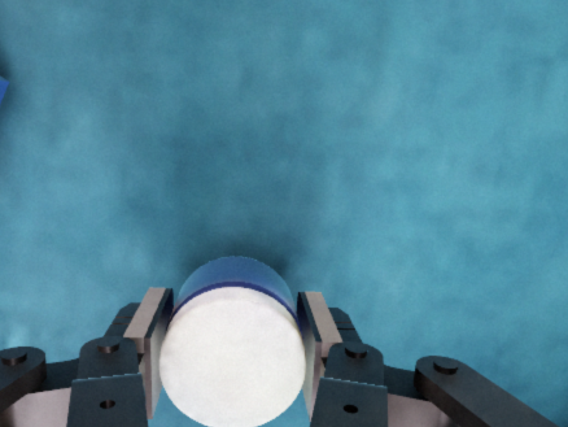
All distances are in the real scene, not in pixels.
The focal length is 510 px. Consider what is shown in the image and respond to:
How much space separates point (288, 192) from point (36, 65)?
0.288ft

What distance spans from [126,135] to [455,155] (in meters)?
0.108

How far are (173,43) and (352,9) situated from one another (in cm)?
5.6

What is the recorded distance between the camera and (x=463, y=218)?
0.177 m

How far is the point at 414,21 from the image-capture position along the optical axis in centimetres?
16.3

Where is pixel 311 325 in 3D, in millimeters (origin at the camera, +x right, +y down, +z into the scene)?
(7, 29, 129)

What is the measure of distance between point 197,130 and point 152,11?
0.122 ft

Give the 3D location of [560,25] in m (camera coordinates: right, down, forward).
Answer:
(0.085, -0.058, 0.167)

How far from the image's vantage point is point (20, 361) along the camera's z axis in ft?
0.324

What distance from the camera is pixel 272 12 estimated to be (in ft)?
0.519

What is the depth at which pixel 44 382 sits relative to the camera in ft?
0.333

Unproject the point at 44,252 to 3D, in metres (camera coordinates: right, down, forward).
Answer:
(-0.082, 0.013, 0.167)

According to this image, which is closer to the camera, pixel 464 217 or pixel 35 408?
pixel 35 408

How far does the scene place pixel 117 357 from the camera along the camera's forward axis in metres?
0.104

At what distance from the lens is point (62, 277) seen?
0.169 m

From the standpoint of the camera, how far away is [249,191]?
0.554ft

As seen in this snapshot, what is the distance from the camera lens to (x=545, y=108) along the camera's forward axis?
6.76 inches

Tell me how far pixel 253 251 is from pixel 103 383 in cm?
9.2

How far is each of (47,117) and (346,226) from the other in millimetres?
104
